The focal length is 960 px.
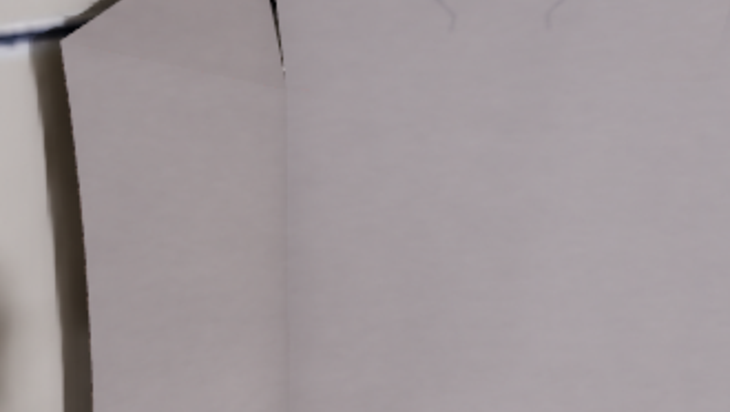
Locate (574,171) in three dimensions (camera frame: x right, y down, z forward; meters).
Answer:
(0.042, -0.007, 0.204)

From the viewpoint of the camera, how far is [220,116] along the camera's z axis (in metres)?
0.183

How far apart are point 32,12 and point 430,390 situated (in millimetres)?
113

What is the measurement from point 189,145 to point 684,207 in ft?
0.335

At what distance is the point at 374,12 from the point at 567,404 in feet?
0.298

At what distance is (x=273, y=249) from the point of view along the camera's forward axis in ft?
0.641

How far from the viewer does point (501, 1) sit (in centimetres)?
19.6

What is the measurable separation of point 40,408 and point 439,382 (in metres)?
0.085

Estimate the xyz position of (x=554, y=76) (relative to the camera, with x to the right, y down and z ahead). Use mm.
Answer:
(37, -25, 200)

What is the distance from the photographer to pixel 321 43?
19.2 centimetres

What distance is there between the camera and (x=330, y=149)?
0.196m

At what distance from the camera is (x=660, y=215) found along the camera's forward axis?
0.680 feet

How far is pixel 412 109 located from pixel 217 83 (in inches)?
1.59

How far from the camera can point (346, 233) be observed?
0.654 ft

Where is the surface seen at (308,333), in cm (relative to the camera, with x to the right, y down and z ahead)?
(-1.2, 2.7, 20.1)

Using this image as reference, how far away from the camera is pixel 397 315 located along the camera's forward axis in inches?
7.99

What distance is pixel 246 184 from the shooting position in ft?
0.621
